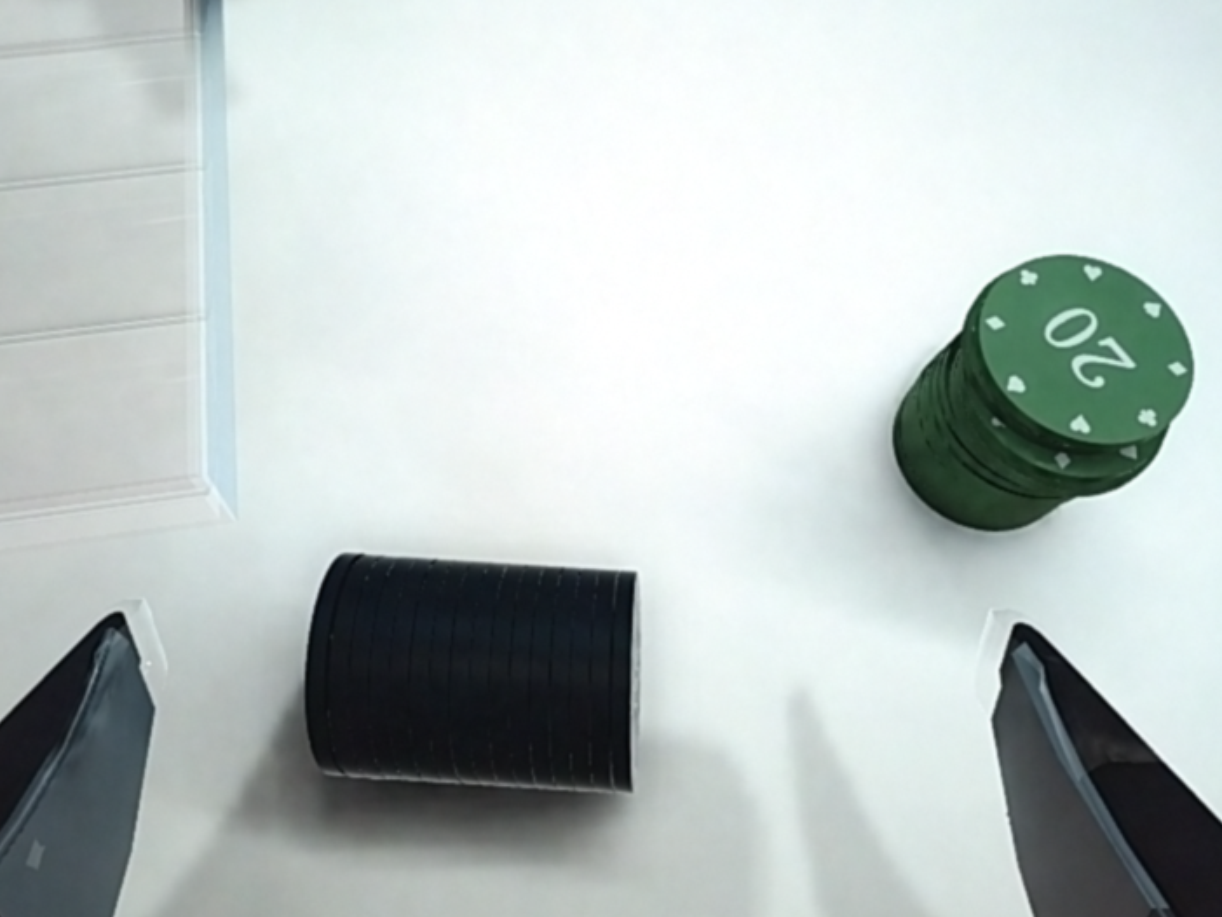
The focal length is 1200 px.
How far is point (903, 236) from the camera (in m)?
0.287
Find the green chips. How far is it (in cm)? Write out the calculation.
Position in the image: (919, 433)
Opposite edges: (916, 380), (1017, 528)
Size in the image = √((1017 − 916)² + (528 − 380)²) = 179 px
True size ≈ 3.8 cm
Depth = focal length × true size / size in the image = 1200 × 3.8 / 179 = 25.5 cm
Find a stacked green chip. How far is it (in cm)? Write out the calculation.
Position in the image: (1086, 349)
Opposite edges: (990, 290), (1177, 414)
Size in the image = √((1177 − 990)² + (414 − 290)²) = 224 px
True size ≈ 3.8 cm
Depth = focal length × true size / size in the image = 1200 × 3.8 / 224 = 20.4 cm
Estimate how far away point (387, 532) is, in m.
0.248
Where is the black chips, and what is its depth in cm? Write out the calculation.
Position in the image: (488, 661)
Opposite edges: (305, 662), (639, 681)
Size in the image = √((639 − 305)² + (681 − 662)²) = 335 px
True size ≈ 5.5 cm
Depth = focal length × true size / size in the image = 1200 × 5.5 / 335 = 19.7 cm
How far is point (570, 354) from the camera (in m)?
0.269
